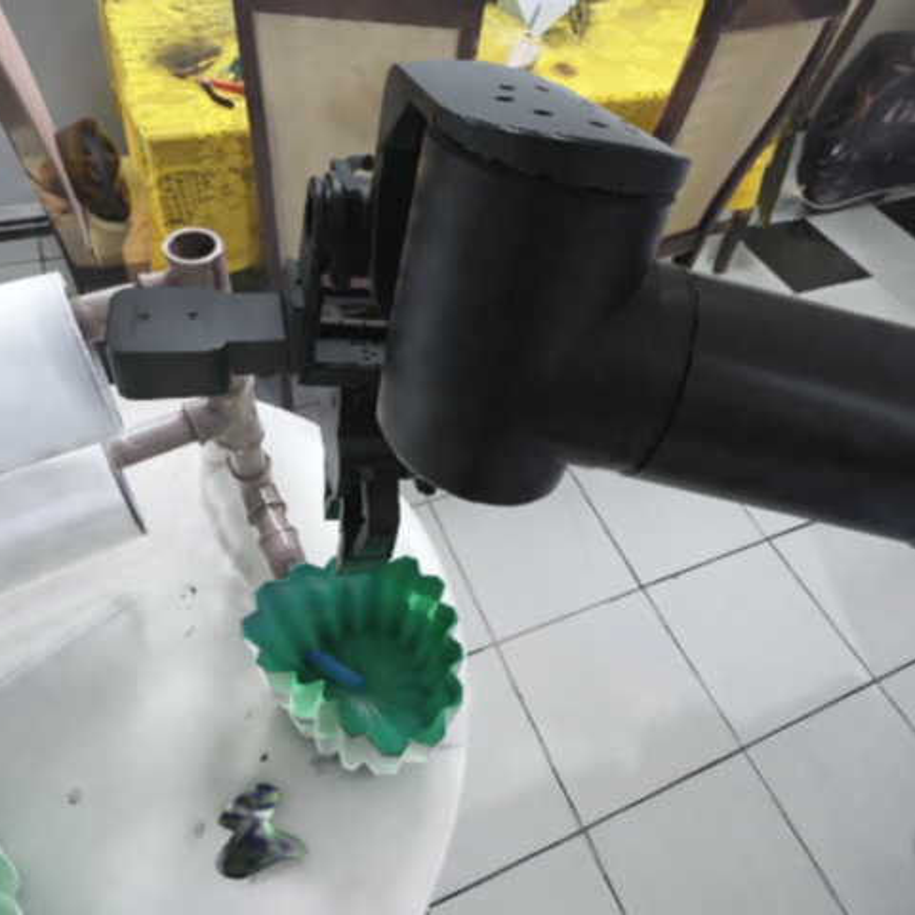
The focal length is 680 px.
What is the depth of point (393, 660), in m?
0.532
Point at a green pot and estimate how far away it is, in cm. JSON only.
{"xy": [338, 647], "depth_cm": 53.4}
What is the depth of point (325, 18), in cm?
105.5
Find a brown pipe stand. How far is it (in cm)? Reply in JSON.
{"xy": [220, 420], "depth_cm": 47.9}
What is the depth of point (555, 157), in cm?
16.7
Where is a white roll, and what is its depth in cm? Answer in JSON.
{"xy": [10, 406], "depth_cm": 34.6}
